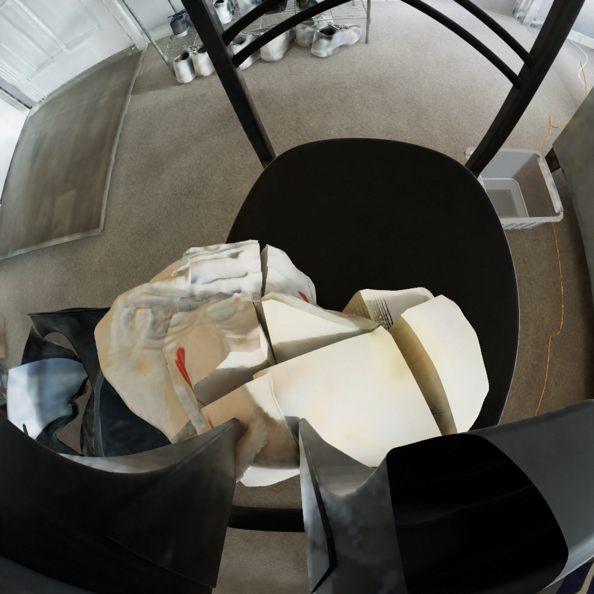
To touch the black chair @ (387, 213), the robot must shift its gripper 13.9 cm to the right, 1.0 cm up and 32.3 cm forward.
